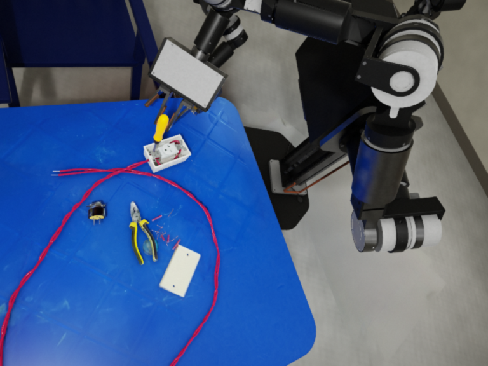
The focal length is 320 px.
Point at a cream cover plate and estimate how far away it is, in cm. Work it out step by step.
Location: (177, 274)
Endpoints: (171, 292), (189, 249)
Span in pixels = sqrt((189 - 171)**2 + (292 - 249)**2) = 47 px
Physical span ~ 11.5 cm
Depth = focal length * physical span / span in pixels = 320 * 11.5 / 47 = 78.3 cm
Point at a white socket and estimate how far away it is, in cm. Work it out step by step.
Location: (160, 152)
Endpoints: (151, 155), (183, 146)
Span in pixels = sqrt((183 - 151)**2 + (155 - 146)**2) = 33 px
Physical span ~ 9.3 cm
Depth = focal length * physical span / span in pixels = 320 * 9.3 / 33 = 90.2 cm
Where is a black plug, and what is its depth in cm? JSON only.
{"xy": [98, 207], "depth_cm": 76.8}
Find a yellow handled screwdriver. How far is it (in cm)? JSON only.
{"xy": [160, 126], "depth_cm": 71.5}
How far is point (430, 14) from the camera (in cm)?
68.1
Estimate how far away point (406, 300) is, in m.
2.047
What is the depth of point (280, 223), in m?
1.499
